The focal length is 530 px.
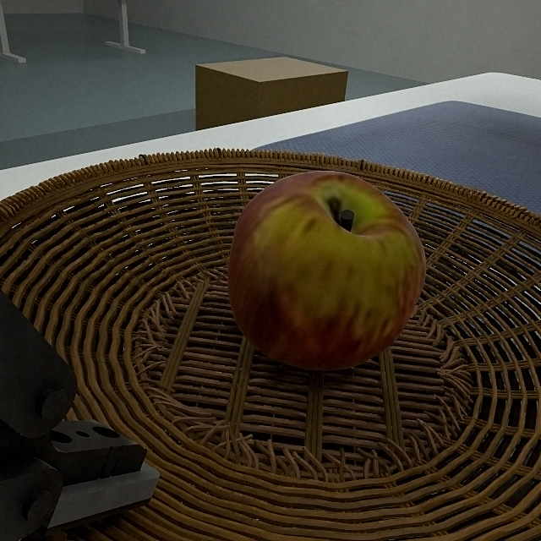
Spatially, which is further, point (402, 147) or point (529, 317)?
point (402, 147)

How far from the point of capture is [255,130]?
1.839ft

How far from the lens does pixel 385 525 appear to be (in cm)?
15.0

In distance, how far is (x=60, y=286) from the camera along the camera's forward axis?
0.740 feet

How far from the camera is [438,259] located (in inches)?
11.56

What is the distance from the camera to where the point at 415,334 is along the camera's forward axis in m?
0.254

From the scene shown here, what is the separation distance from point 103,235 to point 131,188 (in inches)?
1.56

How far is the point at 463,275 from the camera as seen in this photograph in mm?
284

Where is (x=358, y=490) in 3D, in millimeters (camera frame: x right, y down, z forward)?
(28, 71, 170)

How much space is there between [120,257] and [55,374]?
0.183m

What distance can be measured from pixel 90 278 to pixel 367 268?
0.430ft

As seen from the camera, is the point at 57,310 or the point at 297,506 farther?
the point at 57,310

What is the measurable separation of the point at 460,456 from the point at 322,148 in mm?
365

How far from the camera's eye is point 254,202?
198mm

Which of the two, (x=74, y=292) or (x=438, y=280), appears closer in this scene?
(x=74, y=292)

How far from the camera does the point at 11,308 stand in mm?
72

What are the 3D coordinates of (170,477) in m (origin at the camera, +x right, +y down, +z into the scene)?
(-0.030, 0.061, 0.156)
